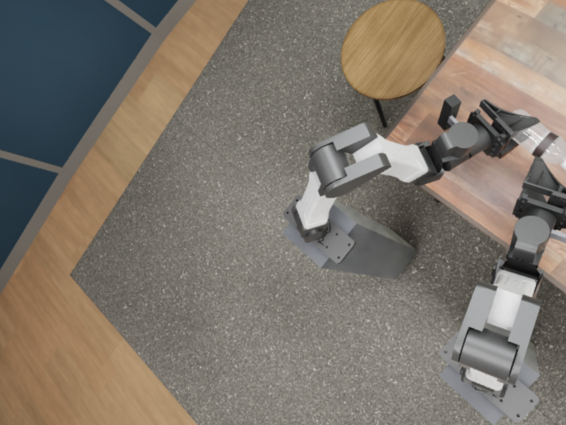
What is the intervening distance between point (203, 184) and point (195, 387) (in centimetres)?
92.5

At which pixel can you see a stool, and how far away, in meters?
(398,66), 1.661 meters

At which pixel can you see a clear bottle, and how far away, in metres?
[537, 142], 1.066 metres

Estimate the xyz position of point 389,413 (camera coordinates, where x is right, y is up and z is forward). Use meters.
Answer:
(0.399, -0.754, 1.938)

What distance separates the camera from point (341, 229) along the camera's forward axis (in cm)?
126.1

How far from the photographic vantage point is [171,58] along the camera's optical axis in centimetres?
265.5

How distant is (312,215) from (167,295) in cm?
154.0

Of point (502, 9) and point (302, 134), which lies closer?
point (502, 9)

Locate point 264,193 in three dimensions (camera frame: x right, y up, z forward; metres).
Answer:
(-0.082, 0.085, 2.303)

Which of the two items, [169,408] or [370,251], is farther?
[169,408]

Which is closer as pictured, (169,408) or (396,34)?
(396,34)

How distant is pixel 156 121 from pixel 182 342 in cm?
110.5

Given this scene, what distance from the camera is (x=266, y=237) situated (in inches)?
89.25

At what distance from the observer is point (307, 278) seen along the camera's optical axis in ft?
7.076

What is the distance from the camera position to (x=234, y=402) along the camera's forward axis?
2.211 m

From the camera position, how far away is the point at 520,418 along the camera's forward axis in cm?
103.7

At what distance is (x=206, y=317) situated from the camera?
2332 mm

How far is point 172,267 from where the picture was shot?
2.452 metres

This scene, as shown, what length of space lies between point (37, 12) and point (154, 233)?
3.529 ft
